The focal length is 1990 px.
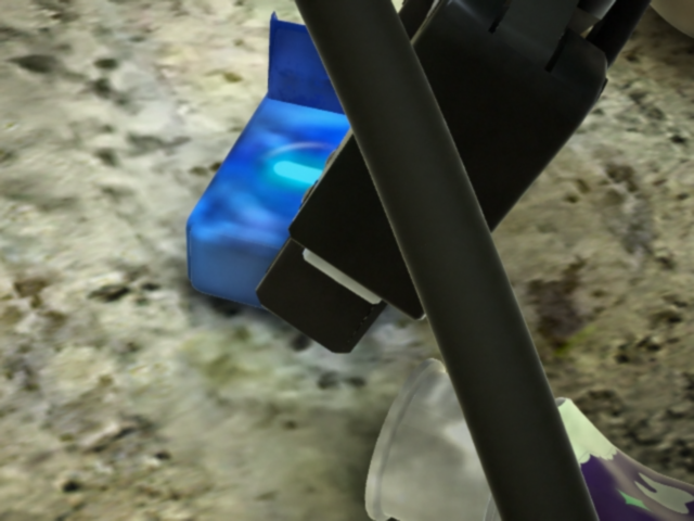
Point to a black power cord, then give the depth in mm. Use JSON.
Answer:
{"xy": [412, 142], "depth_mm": 183}

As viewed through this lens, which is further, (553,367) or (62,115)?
(62,115)

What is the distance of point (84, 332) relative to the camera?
1.340 ft

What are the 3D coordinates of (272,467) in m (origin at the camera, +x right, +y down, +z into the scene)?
(-0.014, 0.040, 0.382)

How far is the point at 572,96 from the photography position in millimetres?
290

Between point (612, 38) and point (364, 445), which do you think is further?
point (364, 445)

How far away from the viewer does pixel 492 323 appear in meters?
0.180

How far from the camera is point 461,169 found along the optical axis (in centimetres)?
18.5

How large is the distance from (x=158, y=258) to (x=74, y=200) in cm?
2.8

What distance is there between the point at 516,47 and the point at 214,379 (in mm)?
132

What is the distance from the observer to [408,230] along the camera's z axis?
183 mm

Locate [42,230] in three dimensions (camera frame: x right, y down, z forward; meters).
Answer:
(-0.066, -0.006, 0.432)

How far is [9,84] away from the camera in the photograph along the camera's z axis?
47.2 cm

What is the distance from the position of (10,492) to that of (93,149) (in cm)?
10.5

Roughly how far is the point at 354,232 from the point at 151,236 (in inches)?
4.71

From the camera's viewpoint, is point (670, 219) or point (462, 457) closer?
point (462, 457)

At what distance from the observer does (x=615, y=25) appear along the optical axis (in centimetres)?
33.4

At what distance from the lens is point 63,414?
0.391m
